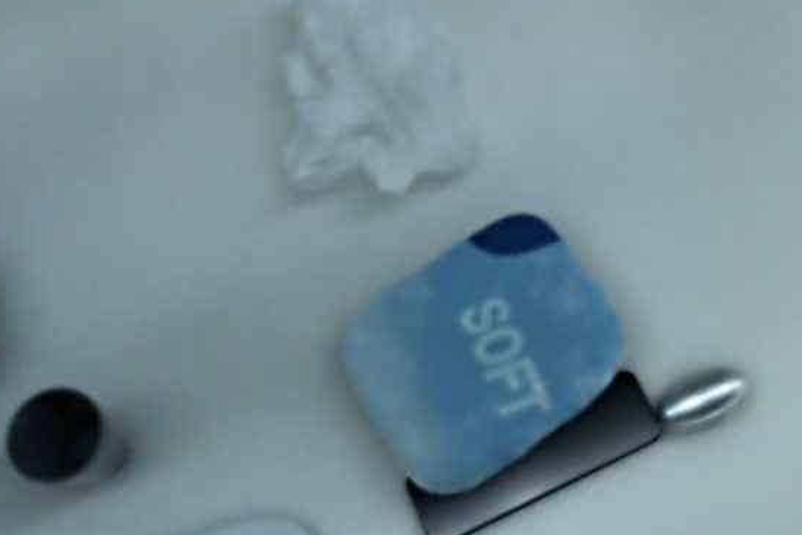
The estimated width of the blue packet located at (513, 348) is 0.14 m.
The dark pen pot located at (49, 443) measures 0.05 m across.
